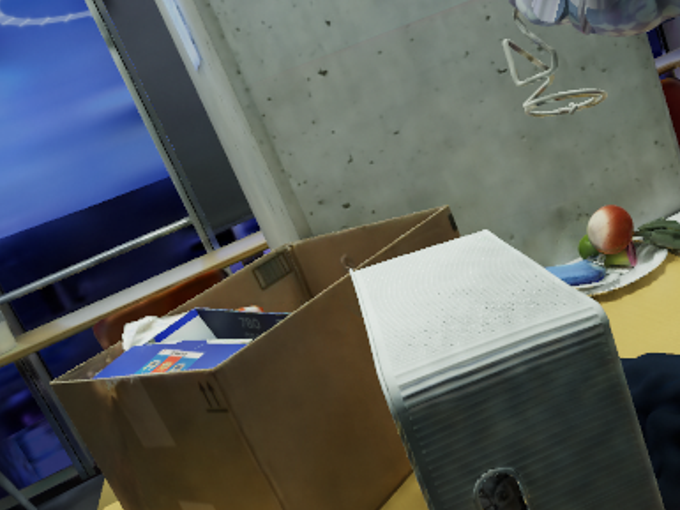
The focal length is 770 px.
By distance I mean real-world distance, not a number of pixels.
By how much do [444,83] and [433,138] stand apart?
0.313 feet

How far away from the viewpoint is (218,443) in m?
0.84

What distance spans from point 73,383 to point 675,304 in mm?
844

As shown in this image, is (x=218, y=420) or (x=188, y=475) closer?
(x=218, y=420)

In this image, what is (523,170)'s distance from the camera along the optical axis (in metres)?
1.39

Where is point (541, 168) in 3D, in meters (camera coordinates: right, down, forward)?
(0.372, -0.160, 1.396)

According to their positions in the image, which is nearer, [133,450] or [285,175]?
[133,450]

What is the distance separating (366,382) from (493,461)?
1.395 ft

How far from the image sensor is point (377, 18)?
1302 mm

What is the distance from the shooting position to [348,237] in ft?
4.08

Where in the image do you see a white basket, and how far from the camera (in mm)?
(511, 346), 507 mm

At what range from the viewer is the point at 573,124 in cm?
140.0

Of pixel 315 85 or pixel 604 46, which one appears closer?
pixel 315 85

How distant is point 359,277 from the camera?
0.81 metres

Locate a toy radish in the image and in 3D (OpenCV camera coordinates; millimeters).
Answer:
(608, 235), at (456, -34, 1268)

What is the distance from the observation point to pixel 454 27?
133.2 cm

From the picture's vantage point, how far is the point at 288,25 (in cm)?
127.4

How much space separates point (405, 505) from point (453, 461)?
422 millimetres

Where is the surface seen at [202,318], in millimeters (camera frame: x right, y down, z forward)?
(-184, 87, 1065)
